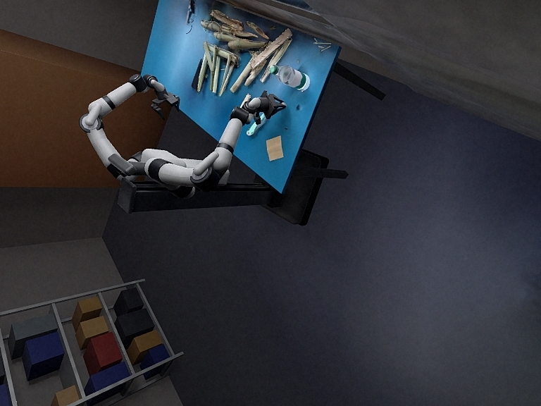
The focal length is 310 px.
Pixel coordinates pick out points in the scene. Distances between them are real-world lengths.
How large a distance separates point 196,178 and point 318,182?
110.8 centimetres

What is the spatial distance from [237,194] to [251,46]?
770 millimetres

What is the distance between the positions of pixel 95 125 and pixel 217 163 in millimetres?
678

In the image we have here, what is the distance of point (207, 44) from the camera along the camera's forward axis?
1608mm

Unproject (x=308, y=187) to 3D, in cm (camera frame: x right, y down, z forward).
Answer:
(24.5, -10.1, 196.9)

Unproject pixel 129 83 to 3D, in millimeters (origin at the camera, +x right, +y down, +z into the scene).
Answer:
(-645, -548, 1415)

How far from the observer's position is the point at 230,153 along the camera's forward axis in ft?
3.650

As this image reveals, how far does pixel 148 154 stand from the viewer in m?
1.370

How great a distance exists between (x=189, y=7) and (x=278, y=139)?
1.018 m

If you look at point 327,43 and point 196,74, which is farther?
point 196,74

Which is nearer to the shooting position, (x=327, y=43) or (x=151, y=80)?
(x=327, y=43)

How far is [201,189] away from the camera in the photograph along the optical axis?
1094mm

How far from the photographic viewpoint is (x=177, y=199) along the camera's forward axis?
1.486 m

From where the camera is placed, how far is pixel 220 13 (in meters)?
1.568

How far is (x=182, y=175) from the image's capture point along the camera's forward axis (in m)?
1.106

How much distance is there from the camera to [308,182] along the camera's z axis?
6.430ft

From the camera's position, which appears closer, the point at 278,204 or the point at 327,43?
the point at 327,43
